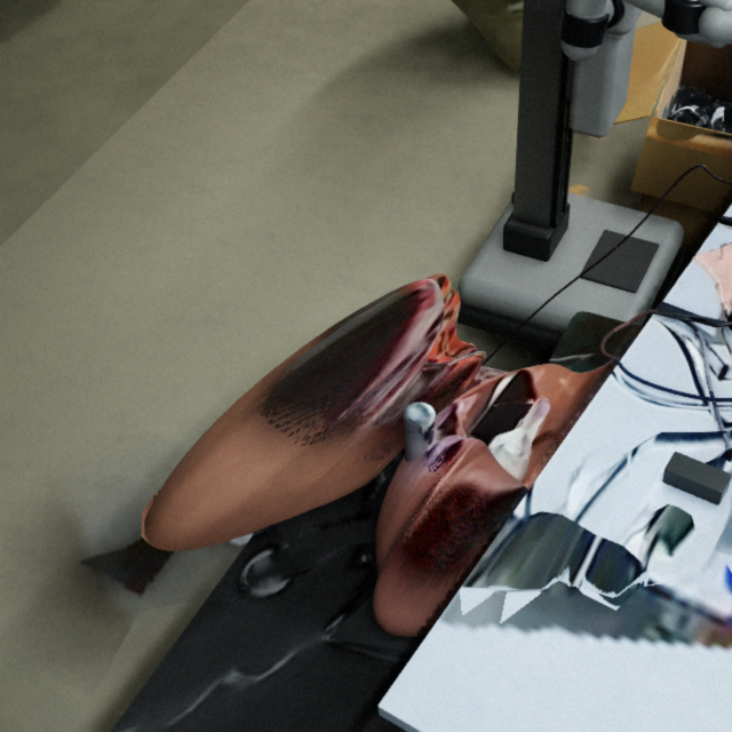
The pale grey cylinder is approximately 5 cm in width.
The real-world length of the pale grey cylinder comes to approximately 11 cm.
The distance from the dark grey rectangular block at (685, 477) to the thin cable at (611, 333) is 38 cm.
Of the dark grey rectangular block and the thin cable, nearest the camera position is the dark grey rectangular block.
